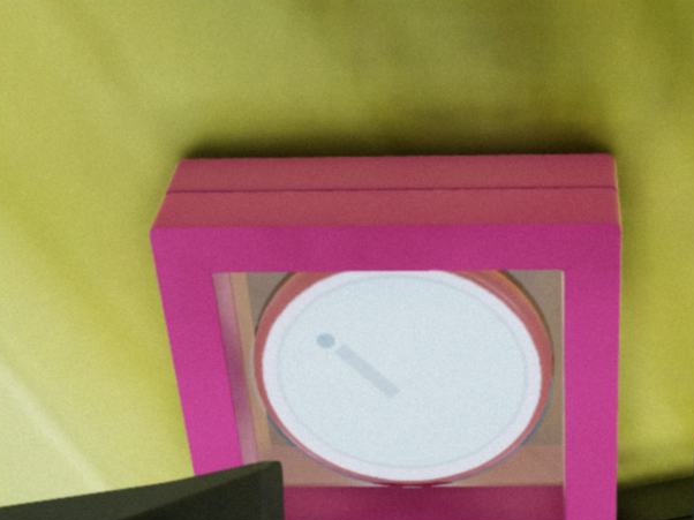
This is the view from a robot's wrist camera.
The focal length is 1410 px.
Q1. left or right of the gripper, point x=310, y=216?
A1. Left.

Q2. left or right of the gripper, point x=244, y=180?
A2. Left.

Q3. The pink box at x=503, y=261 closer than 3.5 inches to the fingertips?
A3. Yes.

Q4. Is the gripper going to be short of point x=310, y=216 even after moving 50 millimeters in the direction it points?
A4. No.

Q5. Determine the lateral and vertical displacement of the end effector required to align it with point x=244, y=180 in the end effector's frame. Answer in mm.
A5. 36 millimeters to the left; 32 millimeters up.

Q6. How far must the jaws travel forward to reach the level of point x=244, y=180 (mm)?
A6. 38 millimeters.

